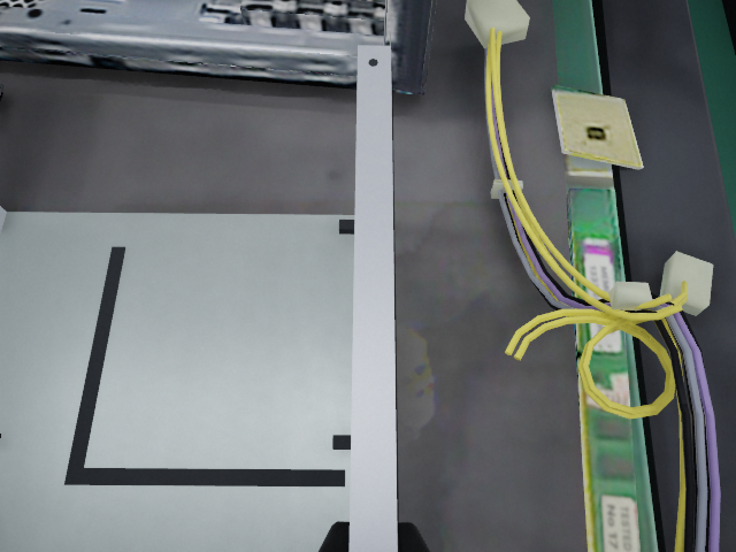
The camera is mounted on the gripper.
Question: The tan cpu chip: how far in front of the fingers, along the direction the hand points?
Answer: 164mm more.

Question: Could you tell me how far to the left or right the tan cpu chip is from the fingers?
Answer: About 91mm to the right.

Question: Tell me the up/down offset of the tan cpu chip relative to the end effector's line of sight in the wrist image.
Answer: A correction of 55mm up.

